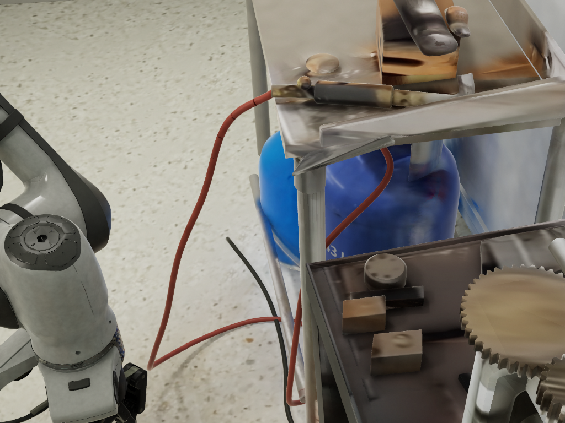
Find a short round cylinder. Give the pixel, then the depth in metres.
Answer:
[388, 269], 1.176 metres

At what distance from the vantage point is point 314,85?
138.4 centimetres

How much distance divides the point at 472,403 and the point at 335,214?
2.852ft

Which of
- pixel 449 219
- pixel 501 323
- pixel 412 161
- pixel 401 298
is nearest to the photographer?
pixel 501 323

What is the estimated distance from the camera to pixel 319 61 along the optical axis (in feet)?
4.776

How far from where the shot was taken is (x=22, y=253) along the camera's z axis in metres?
0.765

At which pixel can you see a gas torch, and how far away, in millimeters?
(357, 94), 1357 millimeters

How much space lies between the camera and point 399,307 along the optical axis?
1.160 meters

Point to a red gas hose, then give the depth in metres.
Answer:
(191, 222), 1.556 metres

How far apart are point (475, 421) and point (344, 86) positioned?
67.8 centimetres

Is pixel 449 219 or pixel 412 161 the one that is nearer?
pixel 412 161

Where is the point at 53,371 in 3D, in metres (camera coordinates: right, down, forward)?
(-0.228, 0.160, 0.838)

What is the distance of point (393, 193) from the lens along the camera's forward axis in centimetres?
161.6

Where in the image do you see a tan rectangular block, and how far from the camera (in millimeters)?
(358, 309), 1118 millimeters

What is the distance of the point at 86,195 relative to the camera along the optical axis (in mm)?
891

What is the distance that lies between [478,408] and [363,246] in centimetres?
87.4

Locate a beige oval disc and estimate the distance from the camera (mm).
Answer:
(325, 66), 1448 mm

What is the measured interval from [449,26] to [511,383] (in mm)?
735

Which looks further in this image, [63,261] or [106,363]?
[106,363]

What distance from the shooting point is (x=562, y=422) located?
2.248ft

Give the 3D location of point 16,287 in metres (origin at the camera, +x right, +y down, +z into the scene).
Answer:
(-0.245, 0.070, 0.776)

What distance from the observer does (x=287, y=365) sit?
209.2 cm
